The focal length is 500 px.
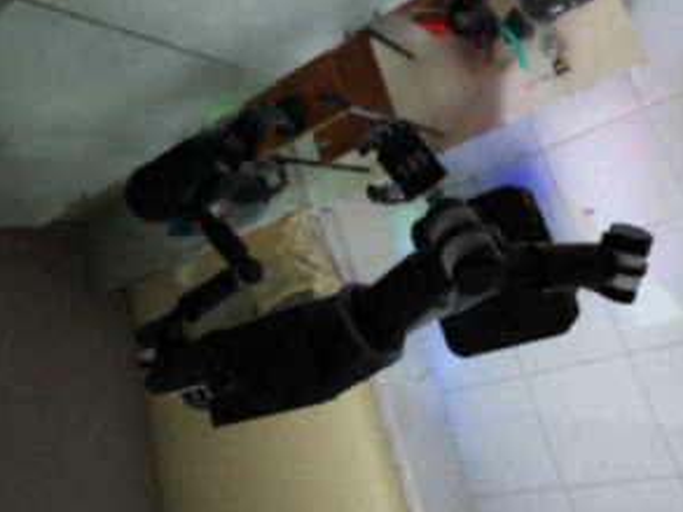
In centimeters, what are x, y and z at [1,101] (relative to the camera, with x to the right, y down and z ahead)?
(-71.7, -34.5, 106.3)

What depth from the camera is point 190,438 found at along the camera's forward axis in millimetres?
2842

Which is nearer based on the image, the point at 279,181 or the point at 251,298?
the point at 279,181

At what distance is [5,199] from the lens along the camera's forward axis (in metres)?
1.63

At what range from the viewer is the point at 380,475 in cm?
226.0

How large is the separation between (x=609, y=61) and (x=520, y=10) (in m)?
0.38

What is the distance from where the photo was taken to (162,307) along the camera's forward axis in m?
2.92

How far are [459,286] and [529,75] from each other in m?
1.19

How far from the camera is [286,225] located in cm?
236.5

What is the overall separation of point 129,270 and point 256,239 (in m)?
0.78

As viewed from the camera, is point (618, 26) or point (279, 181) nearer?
point (618, 26)

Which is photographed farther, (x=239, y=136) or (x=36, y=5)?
(x=239, y=136)

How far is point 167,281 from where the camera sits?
113.55 inches

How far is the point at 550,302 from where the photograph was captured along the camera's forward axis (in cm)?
205.5

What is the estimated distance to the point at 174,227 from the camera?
89.23 inches

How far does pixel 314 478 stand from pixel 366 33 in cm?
186.1

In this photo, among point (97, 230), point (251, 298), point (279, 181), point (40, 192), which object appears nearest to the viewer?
point (40, 192)

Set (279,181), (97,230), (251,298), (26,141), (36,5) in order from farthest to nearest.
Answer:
(97,230) → (251,298) → (279,181) → (26,141) → (36,5)

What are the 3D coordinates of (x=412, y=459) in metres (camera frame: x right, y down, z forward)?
(0.337, 0.823, 2.430)

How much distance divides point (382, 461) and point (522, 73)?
164.5cm

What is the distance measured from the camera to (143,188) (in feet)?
5.69

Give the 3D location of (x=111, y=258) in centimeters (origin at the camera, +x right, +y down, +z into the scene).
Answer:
(-123.2, -4.8, 289.2)

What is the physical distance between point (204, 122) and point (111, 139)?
0.25m
